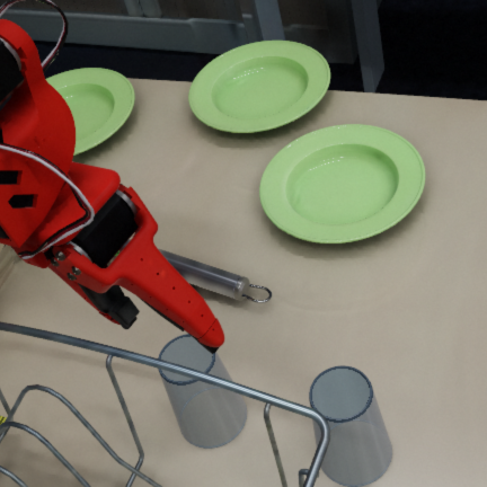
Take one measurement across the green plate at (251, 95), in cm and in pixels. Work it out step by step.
Real span: about 12.7 cm
Edge pixels: (189, 104), (330, 68)
Span in pixels = sqrt((330 - 189)^2 + (104 - 68)^2) = 146 px
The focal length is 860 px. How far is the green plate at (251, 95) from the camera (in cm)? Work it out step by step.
Depth = focal length * real span / span in pixels = 860 * 12.7 / 146 = 74.8 cm
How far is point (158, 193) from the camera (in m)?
0.714
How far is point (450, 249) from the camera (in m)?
0.614
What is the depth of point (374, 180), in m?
0.670
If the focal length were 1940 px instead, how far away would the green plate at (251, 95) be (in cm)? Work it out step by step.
Depth = focal length * real span / span in pixels = 1940 * 12.7 / 146 = 168.8 cm
